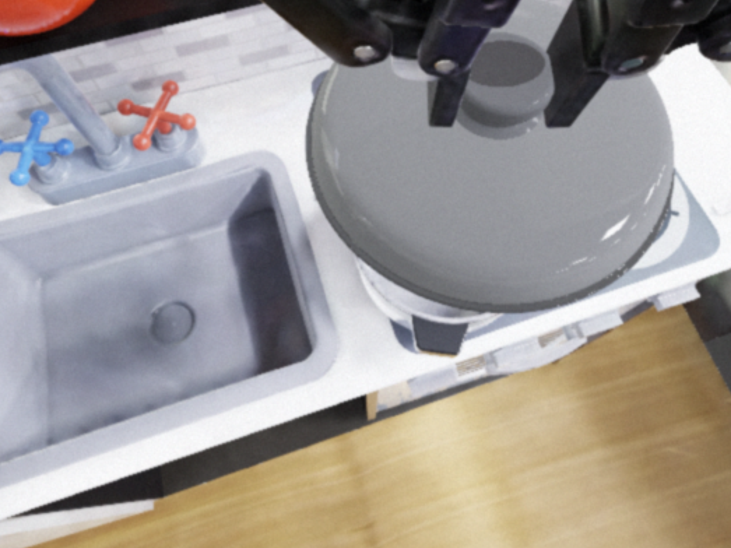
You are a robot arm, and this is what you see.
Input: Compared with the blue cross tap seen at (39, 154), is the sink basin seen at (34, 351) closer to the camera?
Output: No.
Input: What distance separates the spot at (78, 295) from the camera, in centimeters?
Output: 48.1 cm.
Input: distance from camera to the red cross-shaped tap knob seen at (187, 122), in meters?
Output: 0.382 m.
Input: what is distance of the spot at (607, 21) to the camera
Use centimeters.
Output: 11.3 cm.
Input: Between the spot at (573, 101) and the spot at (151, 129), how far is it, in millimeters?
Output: 327 mm.
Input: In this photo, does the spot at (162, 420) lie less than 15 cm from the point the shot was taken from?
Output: No.
